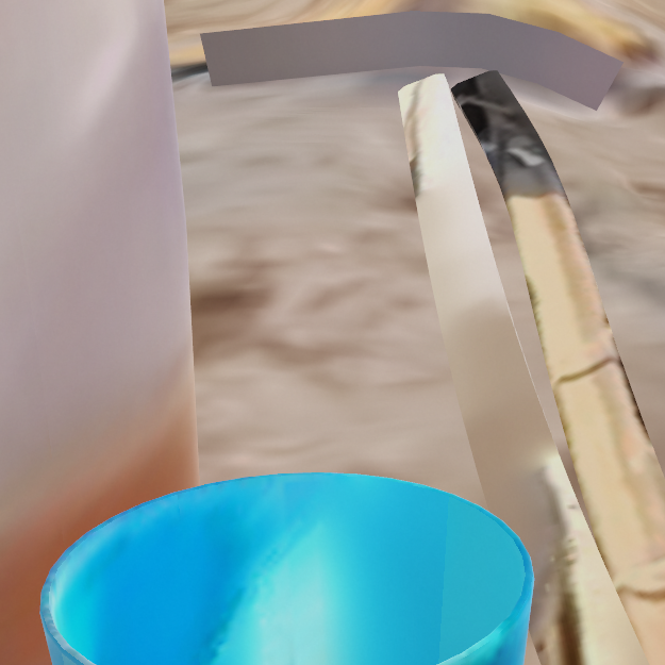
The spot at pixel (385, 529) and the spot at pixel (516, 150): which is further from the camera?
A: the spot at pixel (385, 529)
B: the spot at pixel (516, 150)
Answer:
B
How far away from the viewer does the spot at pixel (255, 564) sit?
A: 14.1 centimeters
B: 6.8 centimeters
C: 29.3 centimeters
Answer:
C
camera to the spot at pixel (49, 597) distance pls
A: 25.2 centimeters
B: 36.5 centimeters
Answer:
A
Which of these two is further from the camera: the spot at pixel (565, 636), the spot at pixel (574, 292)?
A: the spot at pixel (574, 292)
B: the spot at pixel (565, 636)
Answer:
A
